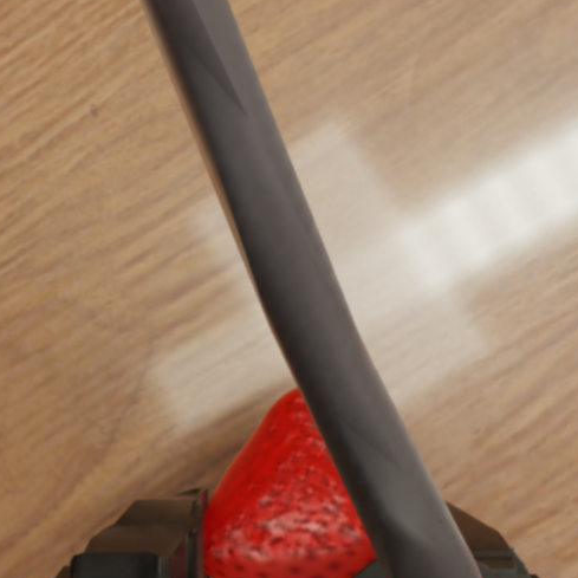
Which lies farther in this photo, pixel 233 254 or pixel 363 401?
pixel 233 254

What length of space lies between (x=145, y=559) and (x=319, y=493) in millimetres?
39

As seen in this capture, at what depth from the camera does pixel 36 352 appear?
22.6 centimetres

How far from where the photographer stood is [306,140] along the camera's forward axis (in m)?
0.225

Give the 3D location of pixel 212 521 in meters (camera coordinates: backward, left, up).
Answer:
(-0.155, 0.015, -0.046)

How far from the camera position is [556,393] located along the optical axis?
0.221 metres

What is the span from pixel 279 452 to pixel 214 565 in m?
0.025

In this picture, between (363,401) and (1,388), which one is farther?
(1,388)

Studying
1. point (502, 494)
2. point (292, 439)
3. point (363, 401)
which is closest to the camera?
point (363, 401)

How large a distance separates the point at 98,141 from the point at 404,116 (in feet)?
0.283

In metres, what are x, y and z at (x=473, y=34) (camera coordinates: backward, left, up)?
(-0.224, -0.052, 0.071)

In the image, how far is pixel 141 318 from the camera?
22.5 centimetres

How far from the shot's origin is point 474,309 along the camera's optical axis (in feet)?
0.730

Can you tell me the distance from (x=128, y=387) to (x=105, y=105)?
0.079 m

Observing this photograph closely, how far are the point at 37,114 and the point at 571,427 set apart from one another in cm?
17.4

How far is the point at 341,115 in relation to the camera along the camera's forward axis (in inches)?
8.84

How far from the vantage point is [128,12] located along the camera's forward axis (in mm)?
227

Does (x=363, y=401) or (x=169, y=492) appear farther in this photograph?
(x=169, y=492)

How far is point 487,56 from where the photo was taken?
22.4 centimetres

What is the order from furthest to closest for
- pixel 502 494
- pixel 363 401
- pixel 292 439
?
pixel 502 494
pixel 292 439
pixel 363 401

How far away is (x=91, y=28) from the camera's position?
22.7 centimetres

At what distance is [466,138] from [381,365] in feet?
0.223

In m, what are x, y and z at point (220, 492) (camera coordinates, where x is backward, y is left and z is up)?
(-0.160, 0.014, -0.041)
